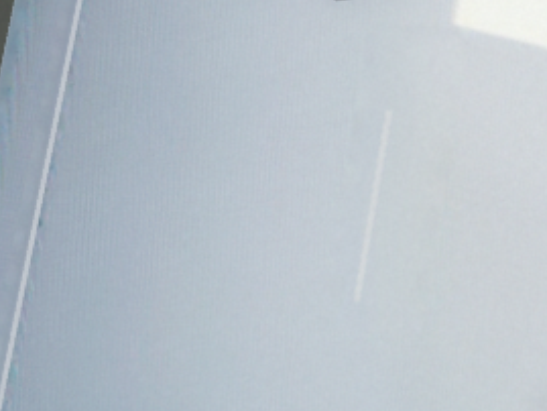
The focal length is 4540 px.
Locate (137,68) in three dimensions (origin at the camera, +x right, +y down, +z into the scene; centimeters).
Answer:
(-3.9, -3.9, 130.4)

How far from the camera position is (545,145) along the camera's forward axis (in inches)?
50.99

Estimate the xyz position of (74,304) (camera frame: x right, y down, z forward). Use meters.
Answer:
(-0.057, 0.028, 1.290)

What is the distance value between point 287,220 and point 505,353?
7.2 cm

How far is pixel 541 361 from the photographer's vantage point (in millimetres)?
1283

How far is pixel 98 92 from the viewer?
130.2cm

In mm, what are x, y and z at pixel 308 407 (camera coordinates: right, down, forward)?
(10, 57, 1281)

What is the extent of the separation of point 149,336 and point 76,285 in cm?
2.6

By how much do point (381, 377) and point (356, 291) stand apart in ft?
0.08

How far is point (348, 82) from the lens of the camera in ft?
4.27

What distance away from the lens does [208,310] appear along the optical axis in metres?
1.29

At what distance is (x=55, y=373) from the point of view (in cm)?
128.5

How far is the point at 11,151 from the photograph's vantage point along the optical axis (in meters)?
1.30

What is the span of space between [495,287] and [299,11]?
98 mm

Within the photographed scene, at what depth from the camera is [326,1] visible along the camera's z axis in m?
1.31

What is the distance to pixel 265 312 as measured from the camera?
1287mm
